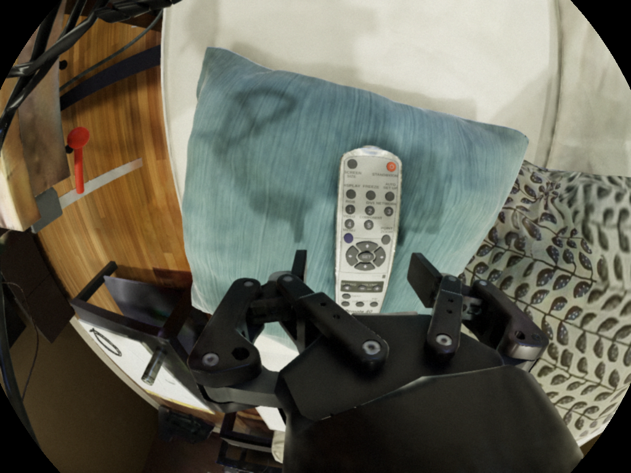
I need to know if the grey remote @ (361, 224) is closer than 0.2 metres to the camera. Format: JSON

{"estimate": true}

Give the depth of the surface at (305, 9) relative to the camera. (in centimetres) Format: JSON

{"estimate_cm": 20.0}

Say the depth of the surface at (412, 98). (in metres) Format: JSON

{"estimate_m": 0.255}

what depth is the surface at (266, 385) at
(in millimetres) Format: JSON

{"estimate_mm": 64}

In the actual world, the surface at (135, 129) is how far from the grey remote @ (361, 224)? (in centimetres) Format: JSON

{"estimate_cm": 105.9}

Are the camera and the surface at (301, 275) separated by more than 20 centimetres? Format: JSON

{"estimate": false}

